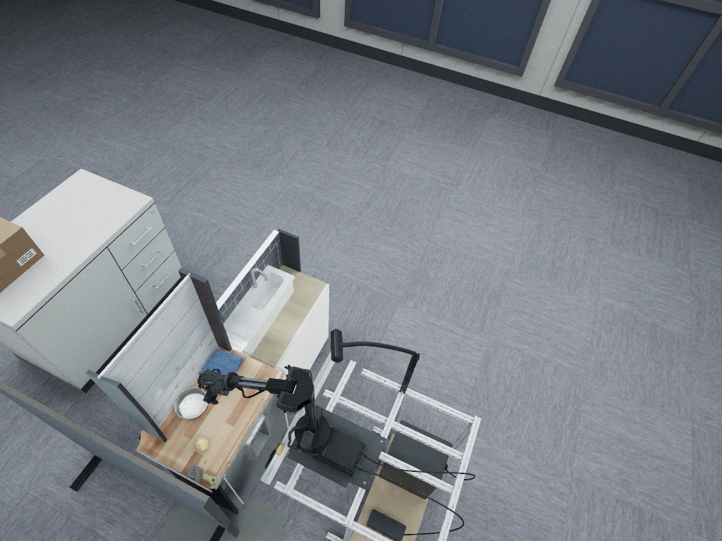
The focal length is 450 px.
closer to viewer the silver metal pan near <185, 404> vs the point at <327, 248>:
The silver metal pan near <185, 404>
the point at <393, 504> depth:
5.7ft
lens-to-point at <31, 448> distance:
6.1ft
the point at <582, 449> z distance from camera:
6.6ft
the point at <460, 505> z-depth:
6.0ft
